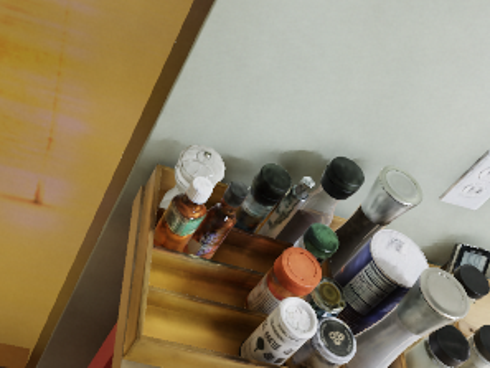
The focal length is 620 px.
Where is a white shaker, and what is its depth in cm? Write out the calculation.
Pixel: (269, 340)
Edge pixels: (263, 320), (295, 351)
Size in pixels = √((295 - 263)² + (351 - 320)²) = 45 px
True size ≈ 4.8 cm
Depth = focal length · true size / size in pixels = 620 · 4.8 / 45 = 66.1 cm
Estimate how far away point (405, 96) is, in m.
0.798
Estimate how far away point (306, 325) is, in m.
0.704
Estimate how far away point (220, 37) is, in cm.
73.8
